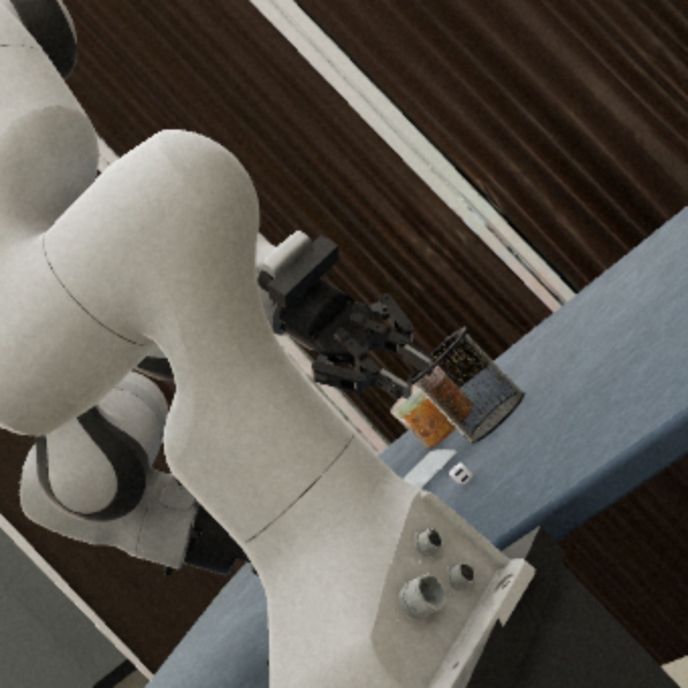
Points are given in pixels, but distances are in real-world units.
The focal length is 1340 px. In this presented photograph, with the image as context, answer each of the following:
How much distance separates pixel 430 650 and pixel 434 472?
0.656 m

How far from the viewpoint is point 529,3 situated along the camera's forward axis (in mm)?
1912

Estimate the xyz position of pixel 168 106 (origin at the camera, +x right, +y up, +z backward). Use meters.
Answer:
(-0.284, 0.386, -2.147)

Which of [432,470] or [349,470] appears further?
[432,470]

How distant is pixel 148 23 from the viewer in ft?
6.799

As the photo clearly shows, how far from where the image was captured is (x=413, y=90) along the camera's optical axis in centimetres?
193.1

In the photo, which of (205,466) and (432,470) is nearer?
(205,466)

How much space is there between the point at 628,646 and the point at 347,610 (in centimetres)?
23.2

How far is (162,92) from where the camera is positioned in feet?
7.016

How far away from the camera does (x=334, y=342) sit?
1481mm

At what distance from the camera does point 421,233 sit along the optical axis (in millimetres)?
2025

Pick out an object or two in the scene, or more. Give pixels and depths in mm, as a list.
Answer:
- black mesh cup [472,395]: 1444 mm

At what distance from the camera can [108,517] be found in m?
1.232

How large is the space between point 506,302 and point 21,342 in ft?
3.999

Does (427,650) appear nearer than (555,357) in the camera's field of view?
Yes

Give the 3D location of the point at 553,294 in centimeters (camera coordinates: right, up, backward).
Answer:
(30.1, 7.3, -195.9)

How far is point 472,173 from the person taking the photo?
1.941m

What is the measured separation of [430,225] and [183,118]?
0.454 metres
